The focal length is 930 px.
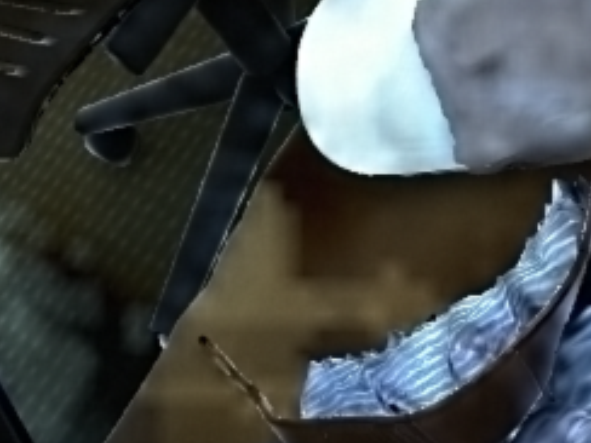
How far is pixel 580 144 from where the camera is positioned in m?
0.388

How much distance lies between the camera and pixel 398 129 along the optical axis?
44.6cm

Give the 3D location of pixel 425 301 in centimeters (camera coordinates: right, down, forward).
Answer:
(5.7, 3.5, 40.8)

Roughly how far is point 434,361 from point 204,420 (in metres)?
0.153

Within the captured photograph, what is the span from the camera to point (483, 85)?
0.414m

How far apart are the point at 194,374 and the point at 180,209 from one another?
2.331ft

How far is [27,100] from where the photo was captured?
2.081 feet

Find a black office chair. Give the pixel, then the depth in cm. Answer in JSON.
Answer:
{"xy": [262, 42], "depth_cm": 97.1}

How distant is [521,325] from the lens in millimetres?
306

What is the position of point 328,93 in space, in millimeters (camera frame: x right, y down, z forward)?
(17, -64, 474)

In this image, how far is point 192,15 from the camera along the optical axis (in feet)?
4.418

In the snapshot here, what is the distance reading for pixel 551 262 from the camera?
1.013 feet

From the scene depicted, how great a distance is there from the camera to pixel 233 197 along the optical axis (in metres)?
0.994
